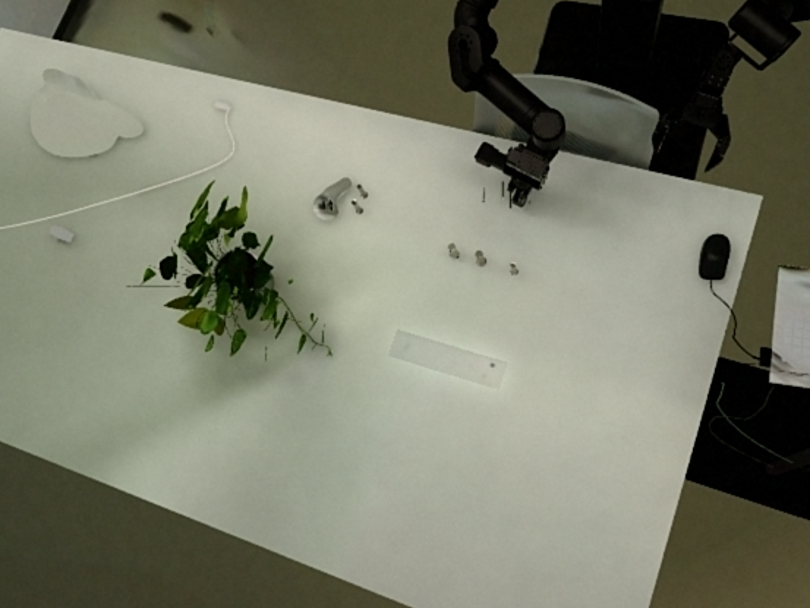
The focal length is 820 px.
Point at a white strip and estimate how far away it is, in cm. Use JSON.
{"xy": [426, 350], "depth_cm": 207.6}
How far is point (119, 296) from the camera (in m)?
2.307
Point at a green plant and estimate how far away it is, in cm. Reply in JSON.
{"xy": [233, 283], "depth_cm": 210.1}
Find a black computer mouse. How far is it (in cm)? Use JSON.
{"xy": [719, 258], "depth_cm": 194.3}
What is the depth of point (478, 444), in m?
1.999
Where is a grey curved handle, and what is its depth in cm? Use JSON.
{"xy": [331, 194], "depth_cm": 219.0}
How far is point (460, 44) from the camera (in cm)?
182.2
